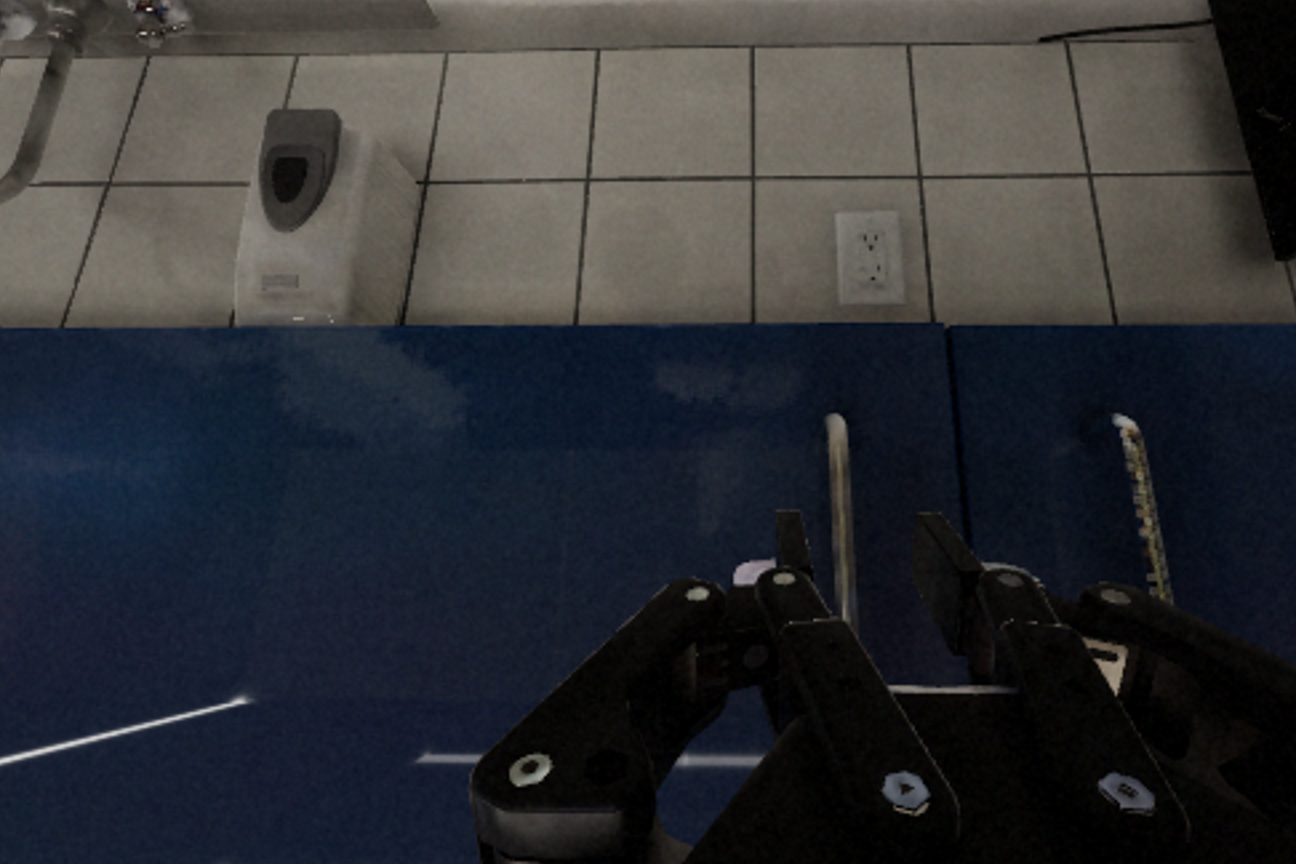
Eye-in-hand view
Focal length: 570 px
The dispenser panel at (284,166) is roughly 75 mm across.
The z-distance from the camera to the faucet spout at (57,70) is 663 mm.
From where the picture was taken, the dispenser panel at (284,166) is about 586 mm away.
